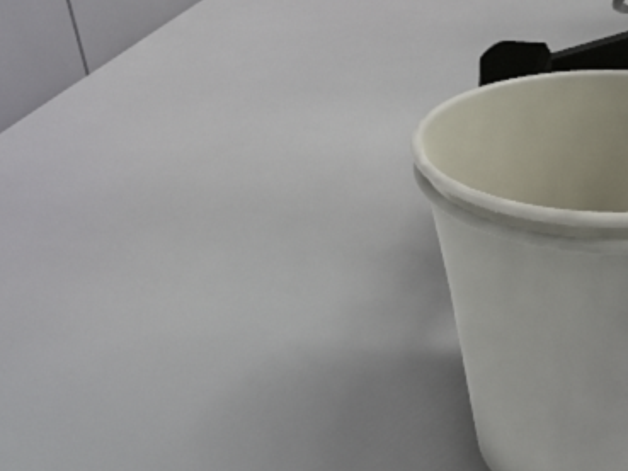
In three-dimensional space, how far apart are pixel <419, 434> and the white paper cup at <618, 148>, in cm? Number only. 9.1
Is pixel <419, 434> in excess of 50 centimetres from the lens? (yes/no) no
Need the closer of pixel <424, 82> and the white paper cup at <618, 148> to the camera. white paper cup at <618, 148>
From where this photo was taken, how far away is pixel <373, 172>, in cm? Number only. 36.0
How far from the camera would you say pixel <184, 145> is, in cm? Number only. 41.5
